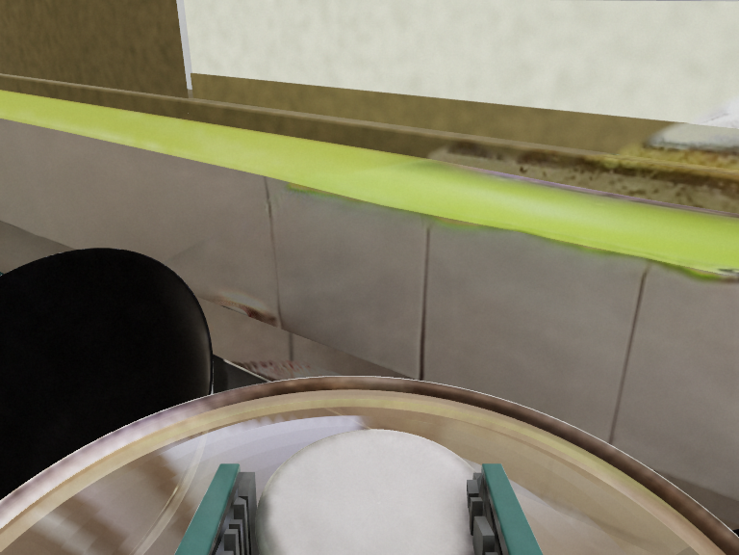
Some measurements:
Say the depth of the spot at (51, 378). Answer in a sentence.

It's about 20.4 inches away.

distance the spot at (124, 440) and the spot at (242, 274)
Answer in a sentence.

I get 14.8 inches.

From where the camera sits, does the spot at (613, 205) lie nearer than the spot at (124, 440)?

No

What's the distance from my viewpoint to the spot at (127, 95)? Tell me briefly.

29.2 inches or so.

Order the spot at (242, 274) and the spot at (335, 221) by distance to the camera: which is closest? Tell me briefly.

the spot at (335, 221)

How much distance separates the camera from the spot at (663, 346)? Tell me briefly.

Maybe 14.8 inches.

